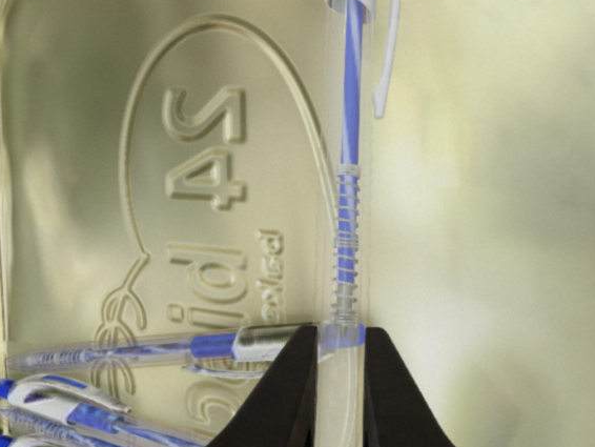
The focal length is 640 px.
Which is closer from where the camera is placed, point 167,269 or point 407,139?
point 407,139

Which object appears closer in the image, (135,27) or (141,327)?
(135,27)

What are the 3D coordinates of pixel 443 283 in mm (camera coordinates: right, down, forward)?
(37, 15, 164)

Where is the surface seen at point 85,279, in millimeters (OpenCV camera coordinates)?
(-70, 18, 225)

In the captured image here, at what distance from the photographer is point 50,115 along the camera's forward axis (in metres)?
0.216

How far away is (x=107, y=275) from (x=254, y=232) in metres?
0.061

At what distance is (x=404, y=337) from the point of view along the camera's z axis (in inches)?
6.80

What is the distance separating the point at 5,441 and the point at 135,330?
76 mm

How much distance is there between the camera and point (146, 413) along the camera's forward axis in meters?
0.225

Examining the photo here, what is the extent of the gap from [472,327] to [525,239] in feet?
0.089

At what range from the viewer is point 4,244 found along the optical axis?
240 millimetres

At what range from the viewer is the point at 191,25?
182 millimetres

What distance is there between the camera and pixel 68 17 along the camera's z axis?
20.3 centimetres

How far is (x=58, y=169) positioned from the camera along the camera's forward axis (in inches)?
8.64

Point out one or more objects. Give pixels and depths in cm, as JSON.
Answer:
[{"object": "pen", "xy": [343, 117], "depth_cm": 11.1}]

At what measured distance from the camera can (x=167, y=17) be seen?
0.607ft

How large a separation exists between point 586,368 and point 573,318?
1.2 cm
